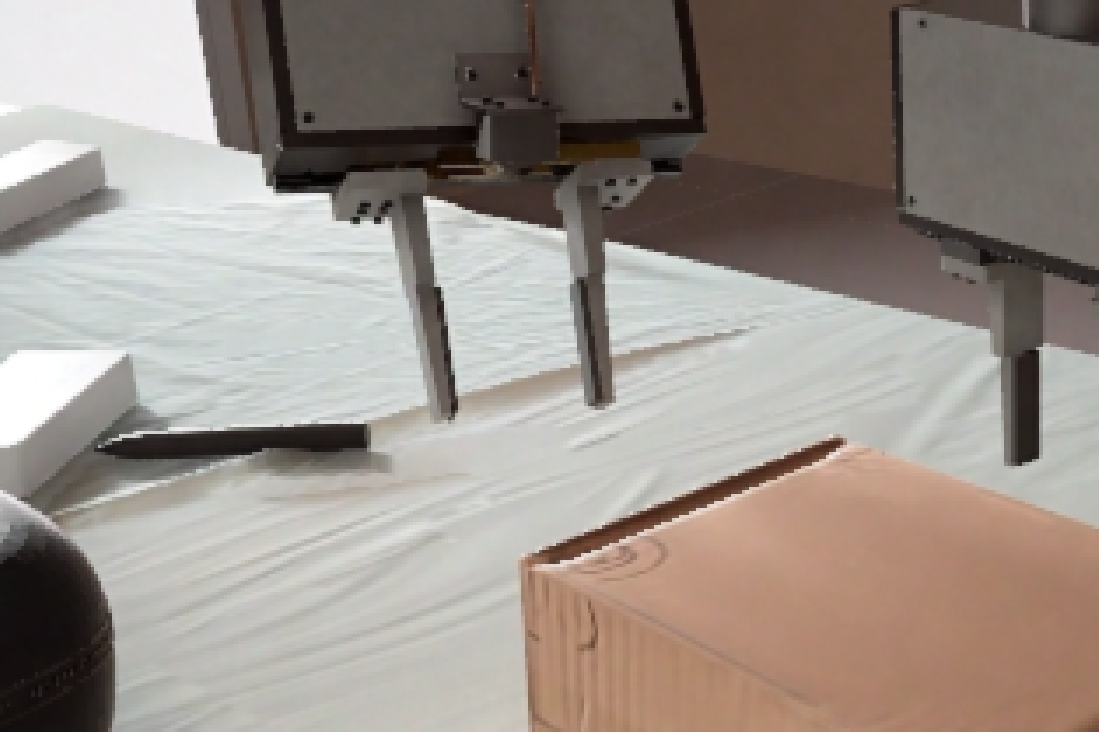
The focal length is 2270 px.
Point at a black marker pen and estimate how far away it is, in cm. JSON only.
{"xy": [159, 443], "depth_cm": 110.3}
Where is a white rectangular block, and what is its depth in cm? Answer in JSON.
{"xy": [26, 404], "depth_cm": 111.8}
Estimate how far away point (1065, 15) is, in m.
0.78
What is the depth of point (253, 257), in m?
1.43
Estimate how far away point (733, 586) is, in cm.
68.7
